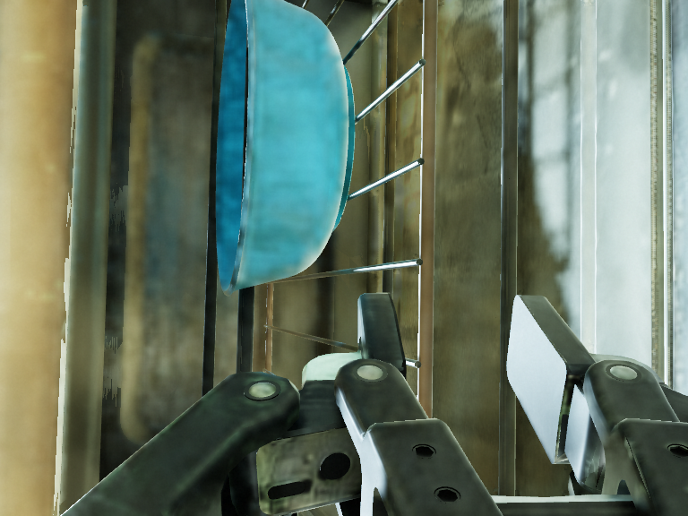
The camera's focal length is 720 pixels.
From the lens, the spot at pixel [544, 253] is about 28.3 cm away.
Measured from the camera, the spot at pixel [598, 173] is 24.4 cm away.
For the blue bowl at [294, 187] versus the spot at pixel [453, 412], closer to the camera is the blue bowl at [294, 187].
